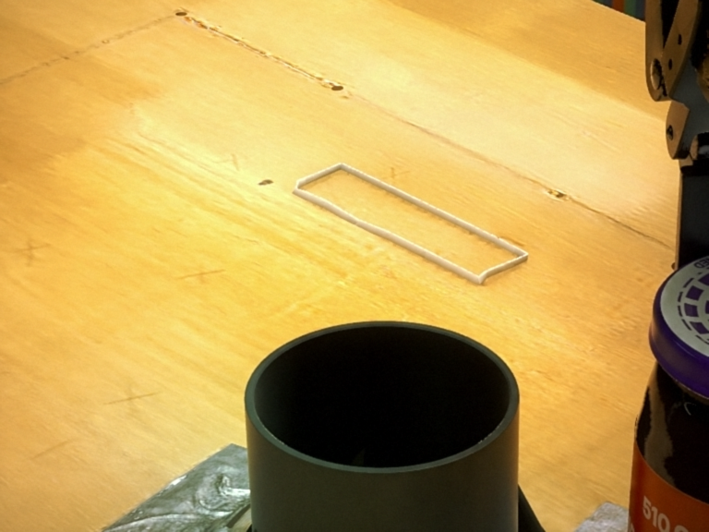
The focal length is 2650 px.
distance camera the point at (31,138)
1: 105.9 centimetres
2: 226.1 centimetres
1

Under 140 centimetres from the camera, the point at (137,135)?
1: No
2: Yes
2

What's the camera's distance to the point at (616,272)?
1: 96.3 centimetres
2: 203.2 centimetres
1

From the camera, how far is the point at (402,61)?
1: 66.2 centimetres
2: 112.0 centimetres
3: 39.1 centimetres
2

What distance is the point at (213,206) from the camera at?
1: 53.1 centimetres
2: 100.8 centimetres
2

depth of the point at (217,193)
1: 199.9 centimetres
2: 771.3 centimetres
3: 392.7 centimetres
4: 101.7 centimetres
4

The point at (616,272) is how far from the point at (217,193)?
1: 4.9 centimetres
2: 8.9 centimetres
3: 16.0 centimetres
3

